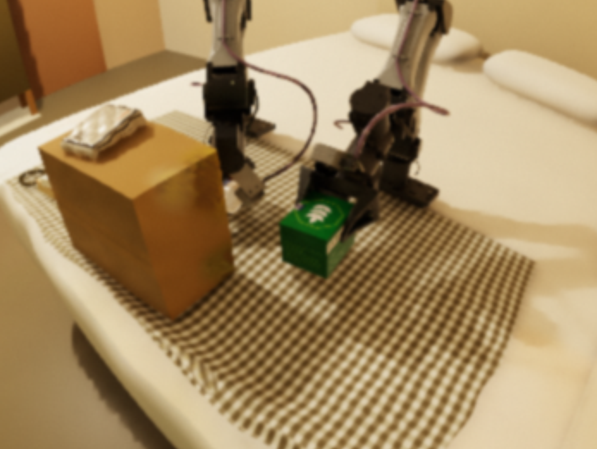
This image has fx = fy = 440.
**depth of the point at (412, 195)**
35.6 inches.

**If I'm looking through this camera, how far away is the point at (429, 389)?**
22.5 inches.

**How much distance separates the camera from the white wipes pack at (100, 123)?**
24.7 inches.

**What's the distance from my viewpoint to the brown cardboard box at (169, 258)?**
24.1 inches.

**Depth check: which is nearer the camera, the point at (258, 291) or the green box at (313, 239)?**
The green box at (313, 239).

